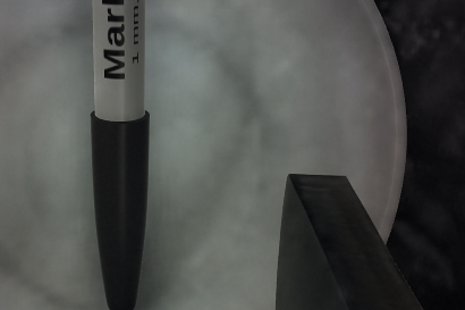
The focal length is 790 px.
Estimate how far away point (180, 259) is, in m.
0.20
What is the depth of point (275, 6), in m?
0.18
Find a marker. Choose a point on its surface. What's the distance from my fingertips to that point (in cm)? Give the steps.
Where the fingertips would meet: pixel (100, 238), depth ~ 9.6 cm
Marker: pixel (113, 74), depth ~ 16.2 cm
Ahead = object depth - fingertip depth = 16.2 - 9.6 = 6.6 cm
Right of the fingertips ~ -0.1 cm
Down from the fingertips ~ -3.1 cm
Straight-line distance = sqrt(ahead**2 + right**2 + down**2) = sqrt(6.6**2 + (-0.1)**2 + (-3.1)**2) = 7.3 cm
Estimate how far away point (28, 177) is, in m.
0.20
